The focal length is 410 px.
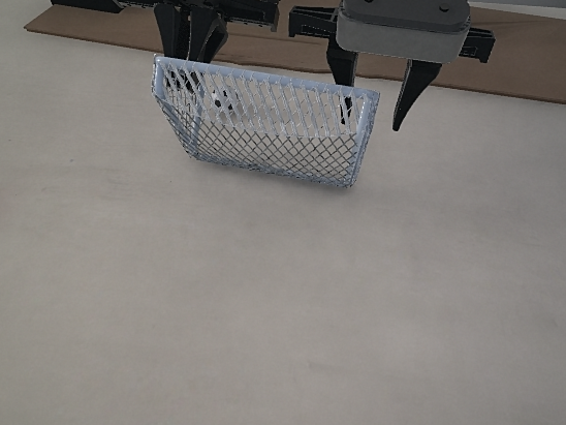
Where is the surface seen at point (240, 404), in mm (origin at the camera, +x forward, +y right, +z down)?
(317, -33, 149)

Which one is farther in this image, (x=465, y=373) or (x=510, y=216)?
(x=510, y=216)

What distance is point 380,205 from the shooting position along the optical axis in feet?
1.481

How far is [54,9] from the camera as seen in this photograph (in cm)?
71.2

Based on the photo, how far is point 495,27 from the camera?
0.702 meters

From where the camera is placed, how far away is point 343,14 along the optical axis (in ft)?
0.841

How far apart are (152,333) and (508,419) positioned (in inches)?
11.66

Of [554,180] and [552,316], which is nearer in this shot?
[552,316]

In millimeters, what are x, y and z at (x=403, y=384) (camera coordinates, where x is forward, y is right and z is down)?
(327, 98, 139)

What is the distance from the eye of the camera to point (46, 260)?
403 millimetres

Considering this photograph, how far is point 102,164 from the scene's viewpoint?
488 millimetres

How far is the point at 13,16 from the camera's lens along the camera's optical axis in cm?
71.5

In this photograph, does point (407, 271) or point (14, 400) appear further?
point (407, 271)

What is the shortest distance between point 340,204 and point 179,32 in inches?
9.27

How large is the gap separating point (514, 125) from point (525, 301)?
0.275 metres

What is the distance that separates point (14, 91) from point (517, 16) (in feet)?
2.689

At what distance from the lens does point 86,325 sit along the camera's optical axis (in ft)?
1.181
